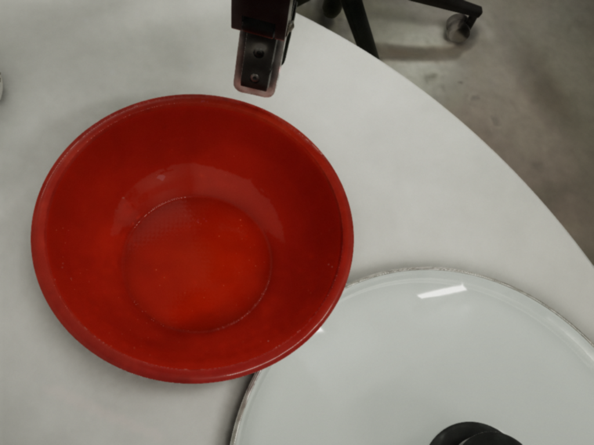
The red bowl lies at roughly 35.2 centimetres from the camera.
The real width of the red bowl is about 16.1 centimetres.
